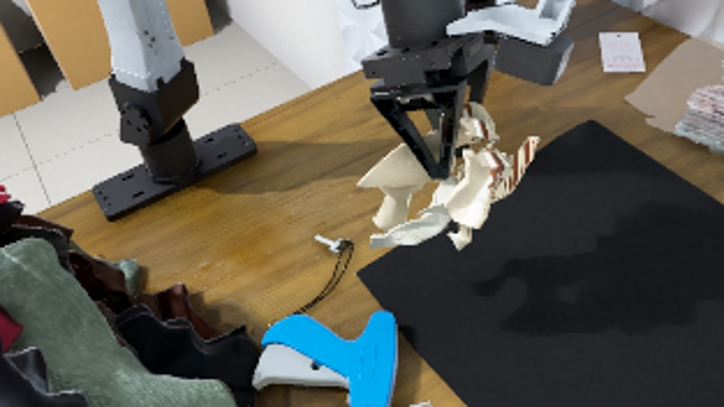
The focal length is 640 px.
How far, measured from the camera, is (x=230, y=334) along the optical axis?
1.950ft

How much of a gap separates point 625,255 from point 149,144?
19.99 inches

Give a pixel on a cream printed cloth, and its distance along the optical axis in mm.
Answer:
(473,197), 470 mm

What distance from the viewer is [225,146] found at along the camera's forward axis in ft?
2.629

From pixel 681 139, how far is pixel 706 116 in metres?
0.034

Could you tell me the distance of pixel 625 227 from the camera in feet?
2.099

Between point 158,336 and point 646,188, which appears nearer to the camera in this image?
point 158,336

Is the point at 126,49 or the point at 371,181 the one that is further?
the point at 126,49

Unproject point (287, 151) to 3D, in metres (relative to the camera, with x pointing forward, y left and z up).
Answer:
(0.800, 0.093, 0.064)

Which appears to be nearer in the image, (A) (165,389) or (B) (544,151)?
(A) (165,389)

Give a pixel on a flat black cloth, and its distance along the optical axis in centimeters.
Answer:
(639,364), 52.9 centimeters

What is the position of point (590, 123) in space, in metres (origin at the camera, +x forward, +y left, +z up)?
(0.765, -0.267, 0.092)

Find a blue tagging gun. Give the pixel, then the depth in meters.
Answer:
[313, 343], 0.554 meters

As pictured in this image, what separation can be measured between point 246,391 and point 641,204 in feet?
1.419

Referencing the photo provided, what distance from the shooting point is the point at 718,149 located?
702 millimetres

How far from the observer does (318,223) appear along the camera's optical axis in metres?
0.700

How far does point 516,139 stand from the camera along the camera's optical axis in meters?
0.766

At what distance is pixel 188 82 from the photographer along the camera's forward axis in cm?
69.4

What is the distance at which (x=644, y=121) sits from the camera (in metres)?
0.764

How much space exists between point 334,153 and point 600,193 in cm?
30.6
